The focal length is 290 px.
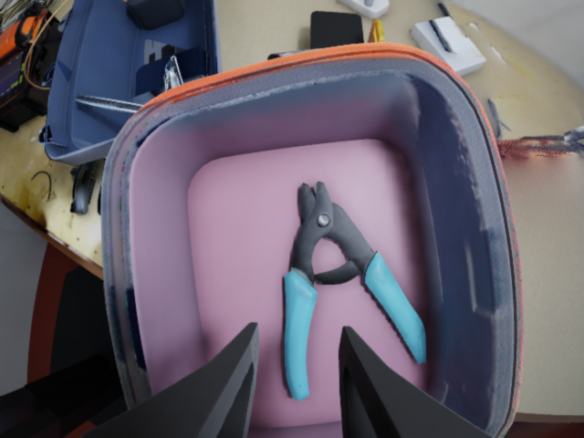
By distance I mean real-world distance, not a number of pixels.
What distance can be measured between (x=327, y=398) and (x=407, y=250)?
0.115 m

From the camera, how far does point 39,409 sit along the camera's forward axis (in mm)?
434

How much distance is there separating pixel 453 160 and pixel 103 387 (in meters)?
0.964

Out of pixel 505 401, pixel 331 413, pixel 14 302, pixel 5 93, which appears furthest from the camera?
pixel 14 302

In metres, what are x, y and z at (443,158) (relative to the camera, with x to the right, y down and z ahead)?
(0.081, -0.032, 0.139)

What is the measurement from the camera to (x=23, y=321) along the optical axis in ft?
3.185

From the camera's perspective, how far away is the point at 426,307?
0.178 meters

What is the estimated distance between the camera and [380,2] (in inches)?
12.79

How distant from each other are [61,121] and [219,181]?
196mm

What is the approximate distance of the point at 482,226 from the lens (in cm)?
11.3

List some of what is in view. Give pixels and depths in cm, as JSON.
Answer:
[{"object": "blue handled wire stripper", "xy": [412, 328], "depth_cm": 16.8}]

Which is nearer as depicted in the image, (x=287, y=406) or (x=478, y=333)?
(x=478, y=333)

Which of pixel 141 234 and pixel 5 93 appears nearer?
pixel 141 234

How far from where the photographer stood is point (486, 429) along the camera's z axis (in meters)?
0.099

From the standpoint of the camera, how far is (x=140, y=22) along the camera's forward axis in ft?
1.068

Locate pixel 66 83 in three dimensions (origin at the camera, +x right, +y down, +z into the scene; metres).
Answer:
(-0.243, -0.146, 0.223)

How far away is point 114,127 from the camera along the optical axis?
0.297m

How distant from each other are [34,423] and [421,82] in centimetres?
85.7
